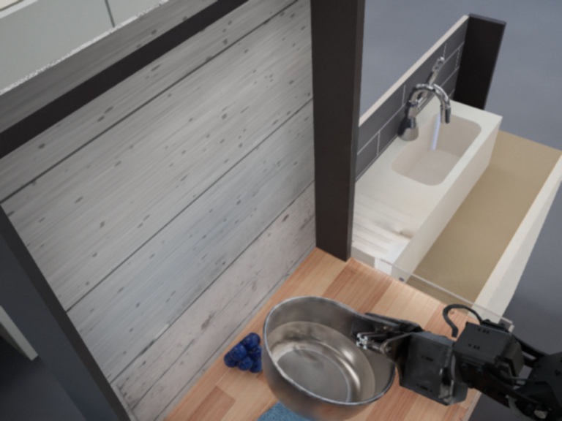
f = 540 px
The blue grapes @ x=247, y=357 — depth? Use m. ~0.57 metres.
Range to pixel x=424, y=36? Use m. ~2.08 metres.
Pixel x=529, y=288 — depth? Use m. ~1.26 metres.
Distance between the blue grapes @ x=247, y=357 and pixel x=424, y=36 please
Use m. ~1.81 metres.
Which is farther out, pixel x=510, y=110 or pixel x=538, y=319? Pixel x=510, y=110.
What's the camera's distance to pixel x=550, y=308? Use m. ~1.22 metres.
What's the spatial distance between pixel x=522, y=305 and pixel x=550, y=308? Use m. ~0.06 metres.
How far away does pixel x=522, y=305 sit from the point where this was shot? Use m. ~1.23 metres.
